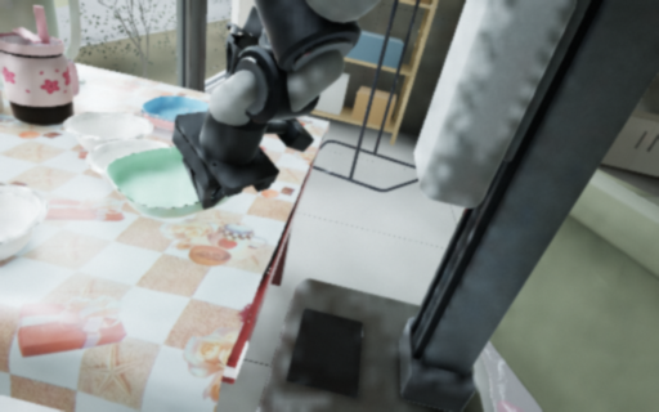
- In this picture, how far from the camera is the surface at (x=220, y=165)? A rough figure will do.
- Around 0.36 m.
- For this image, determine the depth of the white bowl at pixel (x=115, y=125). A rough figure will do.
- Around 0.71 m.
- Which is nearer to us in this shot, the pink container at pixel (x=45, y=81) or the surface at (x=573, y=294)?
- The pink container at pixel (x=45, y=81).
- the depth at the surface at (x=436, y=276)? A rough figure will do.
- Around 0.74 m.
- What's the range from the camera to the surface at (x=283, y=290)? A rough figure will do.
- Around 1.23 m.
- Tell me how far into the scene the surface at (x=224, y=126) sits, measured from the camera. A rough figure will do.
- Around 0.34 m.
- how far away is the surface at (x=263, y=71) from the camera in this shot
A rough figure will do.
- Around 0.28 m.
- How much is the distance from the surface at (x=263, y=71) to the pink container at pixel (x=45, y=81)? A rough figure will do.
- Around 0.61 m.
